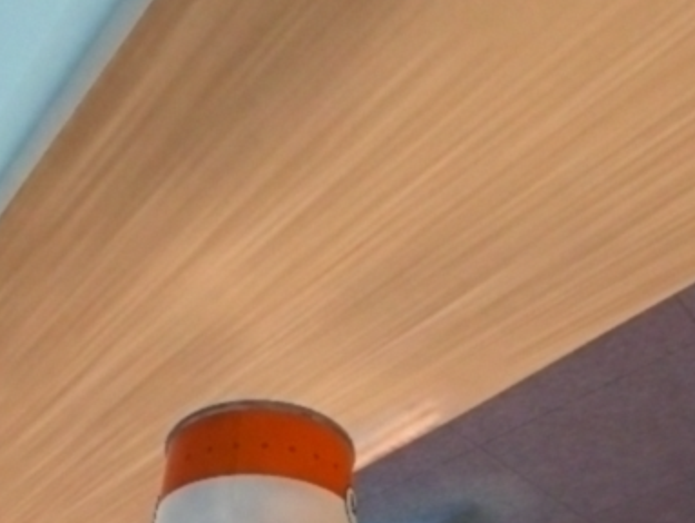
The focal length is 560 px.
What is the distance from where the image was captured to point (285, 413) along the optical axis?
11.9cm

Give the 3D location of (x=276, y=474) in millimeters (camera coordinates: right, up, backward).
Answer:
(-14, -42, -107)

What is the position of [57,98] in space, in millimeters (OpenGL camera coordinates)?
(-23, 13, -44)

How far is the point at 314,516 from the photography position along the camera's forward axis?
0.345 ft

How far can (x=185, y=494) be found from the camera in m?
0.106

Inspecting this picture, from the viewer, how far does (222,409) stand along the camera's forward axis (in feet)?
0.387

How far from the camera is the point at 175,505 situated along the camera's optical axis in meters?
0.106

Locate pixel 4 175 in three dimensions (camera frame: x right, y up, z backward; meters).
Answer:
(-0.030, 0.007, -0.047)

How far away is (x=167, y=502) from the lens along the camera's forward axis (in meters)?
0.109

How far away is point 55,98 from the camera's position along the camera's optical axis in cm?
4.4

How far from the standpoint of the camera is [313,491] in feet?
0.357

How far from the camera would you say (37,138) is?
48mm
